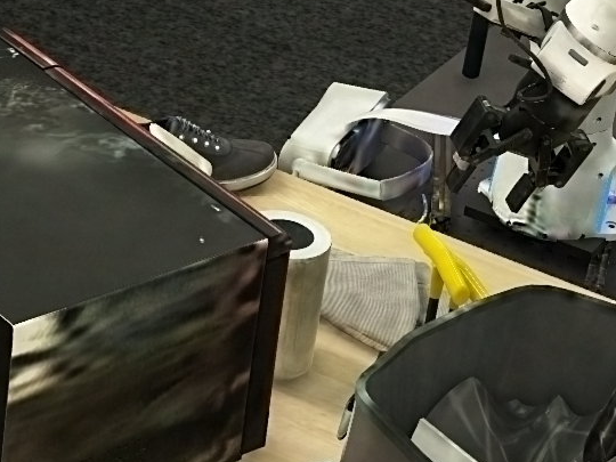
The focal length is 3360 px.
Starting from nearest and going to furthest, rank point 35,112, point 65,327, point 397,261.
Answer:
point 65,327
point 35,112
point 397,261

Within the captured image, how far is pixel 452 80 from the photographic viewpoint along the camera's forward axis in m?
4.478

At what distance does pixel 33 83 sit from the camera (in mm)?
3464

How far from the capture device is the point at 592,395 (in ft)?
10.642

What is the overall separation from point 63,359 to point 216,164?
0.777 meters

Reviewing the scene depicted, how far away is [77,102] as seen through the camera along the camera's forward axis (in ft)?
11.293

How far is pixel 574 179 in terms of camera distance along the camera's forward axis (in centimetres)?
403.5

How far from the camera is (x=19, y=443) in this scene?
3.156 meters

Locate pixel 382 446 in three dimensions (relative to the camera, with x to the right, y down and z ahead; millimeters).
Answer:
(66, 192, 2987)

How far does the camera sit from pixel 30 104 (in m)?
3.427

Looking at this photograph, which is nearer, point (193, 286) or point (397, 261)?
point (193, 286)

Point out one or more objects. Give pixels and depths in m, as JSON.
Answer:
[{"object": "headset", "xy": [338, 128], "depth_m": 4.136}]

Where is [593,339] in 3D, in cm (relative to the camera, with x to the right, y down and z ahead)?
(27.3, 10.4, 321.3)

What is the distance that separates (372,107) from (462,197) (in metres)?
0.159

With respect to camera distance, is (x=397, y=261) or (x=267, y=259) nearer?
(x=267, y=259)

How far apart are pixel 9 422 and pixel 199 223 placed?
11.22 inches

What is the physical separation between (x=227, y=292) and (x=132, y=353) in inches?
4.58

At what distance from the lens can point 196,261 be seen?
3.203 meters
